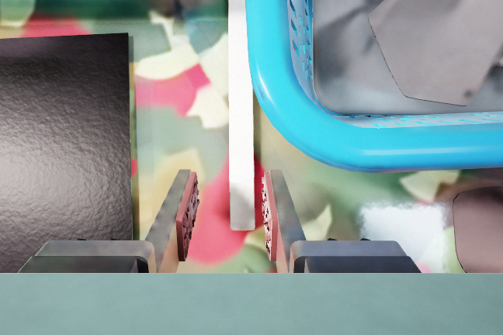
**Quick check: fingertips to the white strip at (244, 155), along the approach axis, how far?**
22 mm.

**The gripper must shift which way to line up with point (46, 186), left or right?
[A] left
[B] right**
A

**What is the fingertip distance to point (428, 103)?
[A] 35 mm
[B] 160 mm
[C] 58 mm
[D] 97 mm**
D

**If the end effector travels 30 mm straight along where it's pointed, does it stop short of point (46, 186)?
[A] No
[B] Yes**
A

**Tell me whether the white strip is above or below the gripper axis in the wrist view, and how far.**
7 mm up.

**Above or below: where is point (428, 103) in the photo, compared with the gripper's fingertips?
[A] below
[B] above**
B

